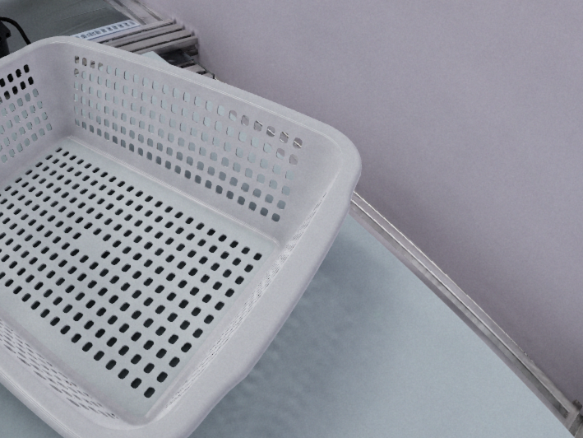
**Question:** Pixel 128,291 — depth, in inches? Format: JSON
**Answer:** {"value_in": 12.8}

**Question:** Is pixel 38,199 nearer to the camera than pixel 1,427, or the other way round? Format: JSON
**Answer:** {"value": "pixel 1,427"}

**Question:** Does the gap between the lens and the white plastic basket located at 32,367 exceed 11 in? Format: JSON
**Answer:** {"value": false}

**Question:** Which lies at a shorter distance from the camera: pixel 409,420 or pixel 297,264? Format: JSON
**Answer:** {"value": "pixel 297,264"}

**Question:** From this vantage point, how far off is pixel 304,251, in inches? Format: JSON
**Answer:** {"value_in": 9.7}

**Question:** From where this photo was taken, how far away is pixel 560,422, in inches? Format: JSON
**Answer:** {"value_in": 12.0}

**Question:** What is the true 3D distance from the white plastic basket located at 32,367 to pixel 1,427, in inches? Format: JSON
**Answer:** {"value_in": 4.1}

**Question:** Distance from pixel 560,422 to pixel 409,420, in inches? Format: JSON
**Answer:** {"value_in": 5.7}

